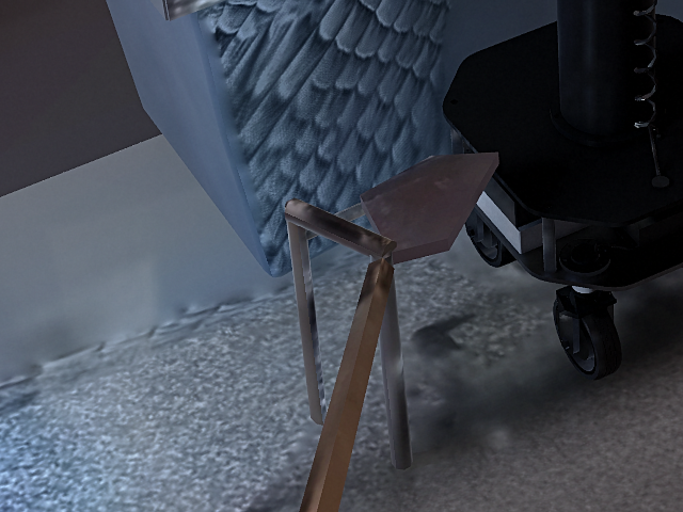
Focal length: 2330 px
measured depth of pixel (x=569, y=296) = 3.87 m.
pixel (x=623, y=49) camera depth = 3.69 m.
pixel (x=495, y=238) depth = 4.13 m.
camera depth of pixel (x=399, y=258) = 3.56 m.
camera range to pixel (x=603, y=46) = 3.68 m.
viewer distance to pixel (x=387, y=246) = 3.53 m.
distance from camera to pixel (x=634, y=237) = 3.83 m.
